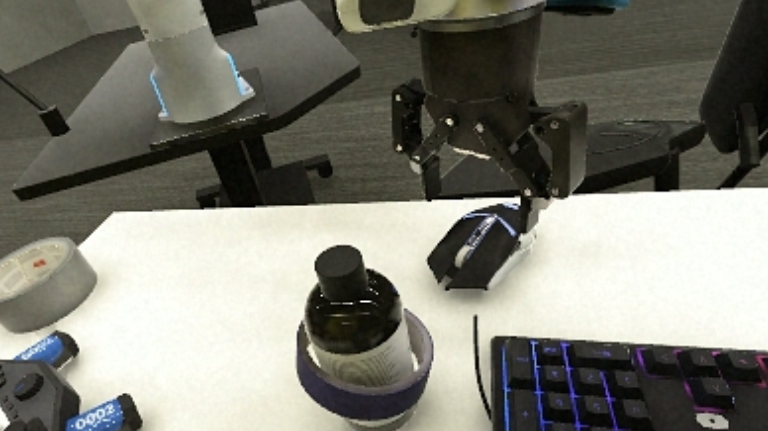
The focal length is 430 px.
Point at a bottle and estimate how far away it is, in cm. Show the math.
Position in the image: (375, 390)
Opposite edges: (306, 296), (417, 407)
Size in the image = √((417 − 306)² + (407 − 296)²) = 157 px
Physical size ≈ 9.5 cm
Distance = focal length × physical size ÷ size in the image = 430 × 9.5 ÷ 157 = 26.0 cm
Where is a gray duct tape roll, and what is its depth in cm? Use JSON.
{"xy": [34, 275], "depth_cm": 50.7}
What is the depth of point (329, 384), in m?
0.24
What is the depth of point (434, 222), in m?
0.45
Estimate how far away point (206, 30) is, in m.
0.74
